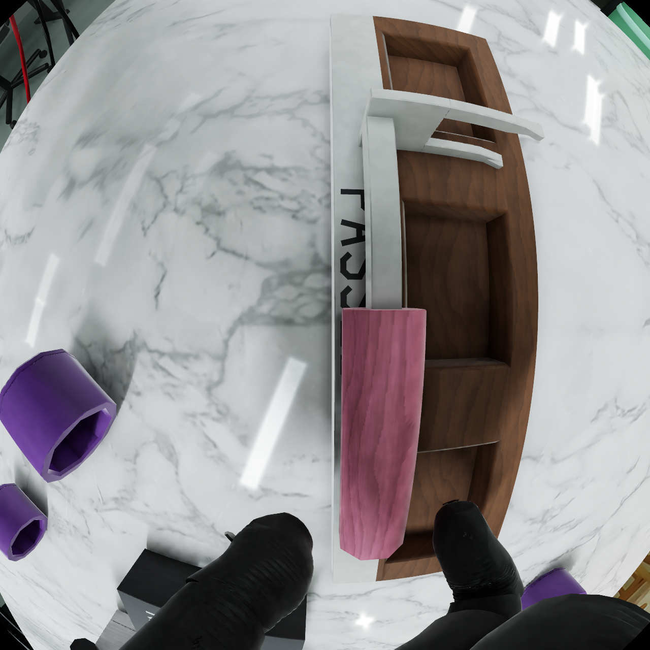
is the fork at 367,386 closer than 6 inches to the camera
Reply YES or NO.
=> YES
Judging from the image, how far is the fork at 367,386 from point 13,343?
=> That's roughly 7.2 inches.
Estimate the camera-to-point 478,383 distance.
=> Point 478,383 sits about 3.3 inches away.
